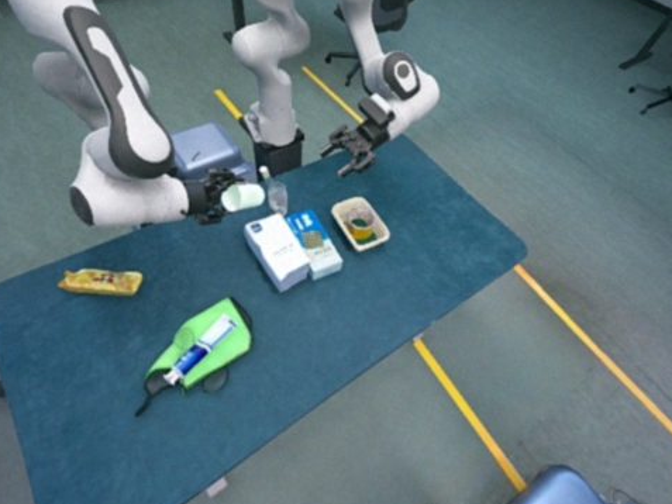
I'd like the distance from the camera to the white paper cup located at (x=233, y=200). Measure in inches. 35.3 inches
Next: the beige plastic box located at (x=343, y=209) or the spot at (x=72, y=348), which is closer to the camera? the spot at (x=72, y=348)
Range to the yellow tape roll located at (x=358, y=234) (inches)? 42.9 inches
Order the golden snack packet located at (x=86, y=285) and the spot at (x=545, y=411) by distance to the camera: which is closest? the golden snack packet located at (x=86, y=285)
